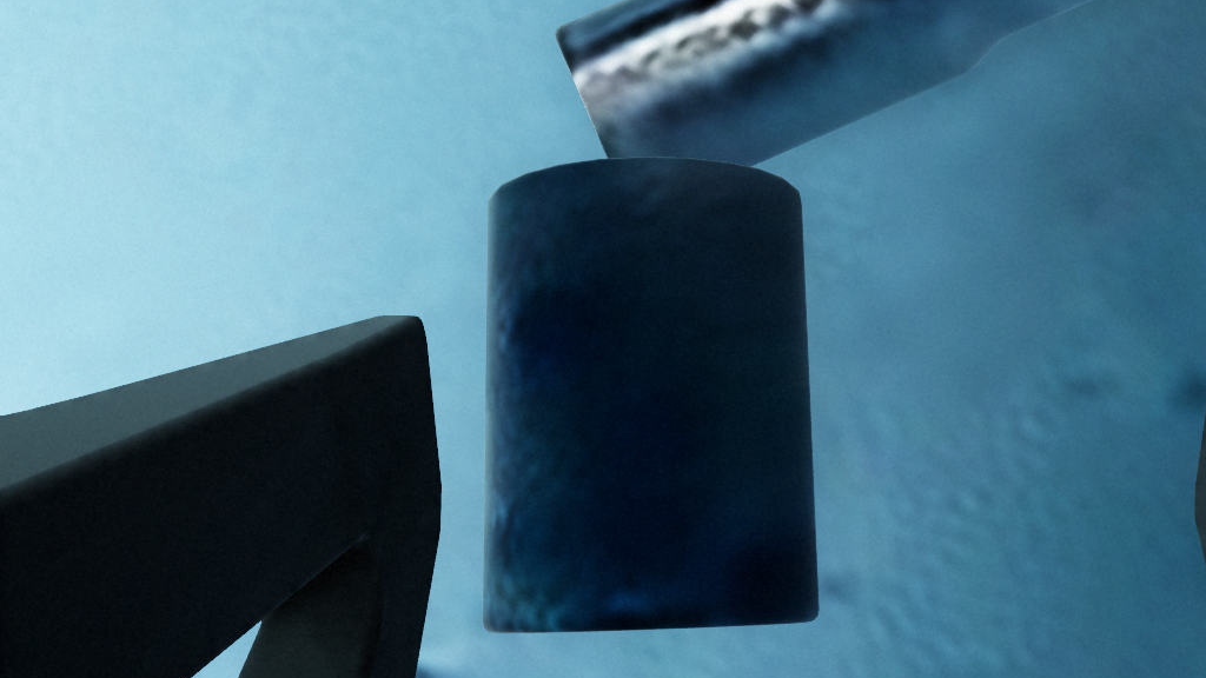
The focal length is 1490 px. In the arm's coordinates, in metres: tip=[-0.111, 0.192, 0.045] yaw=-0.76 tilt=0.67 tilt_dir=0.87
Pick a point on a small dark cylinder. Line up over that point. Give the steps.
Small dark cylinder: pixel (631, 327)
Going straight down, the gripper lands at: (821, 461)
Error right in the picture ≈ -0.012 m
Error up in the picture ≈ 0.007 m
Picture right, in the arm's axes = (cos(yaw), sin(yaw)) = (cos(-0.76), sin(-0.76)) = (0.725, -0.689)
Picture up, in the arm's axes = (-sin(yaw), cos(yaw)) = (0.689, 0.725)
Move = error right × picture right + error up × picture up = -0.012 × (0.725, -0.689) + 0.007 × (0.689, 0.725) = (-0.004, 0.013) m
Target = tip + move = (-0.111, 0.192) + (-0.004, 0.013) = (-0.115, 0.205) m
Distance to move = √((-0.004)² + 0.013²) = 0.014 m
Lined up to begin with (within 0.02 m)? 0.014 < 0.02, so yes
